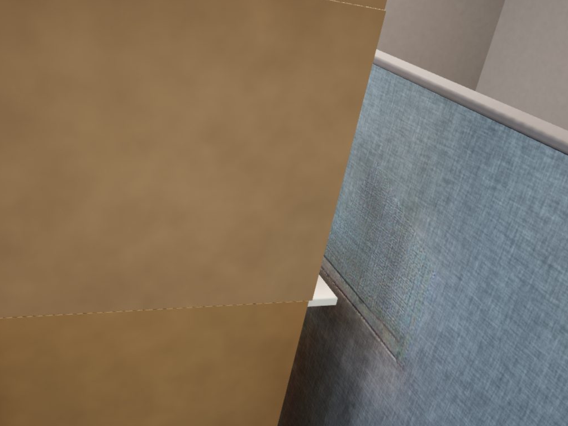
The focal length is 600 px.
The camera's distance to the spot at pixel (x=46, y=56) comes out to 43.3 cm.
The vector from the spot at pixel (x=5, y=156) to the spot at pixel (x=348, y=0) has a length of 30.3 cm.
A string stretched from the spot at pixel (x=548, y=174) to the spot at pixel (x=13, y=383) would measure 50.6 cm.
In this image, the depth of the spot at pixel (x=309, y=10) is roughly 49.3 cm.
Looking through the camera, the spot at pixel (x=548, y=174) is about 50.2 cm away.
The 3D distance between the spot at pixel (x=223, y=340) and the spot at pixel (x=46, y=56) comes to 32.5 cm.
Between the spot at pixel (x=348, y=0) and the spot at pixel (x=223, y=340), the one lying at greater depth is the spot at pixel (x=223, y=340).
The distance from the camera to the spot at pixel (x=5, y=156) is 45.3 cm.
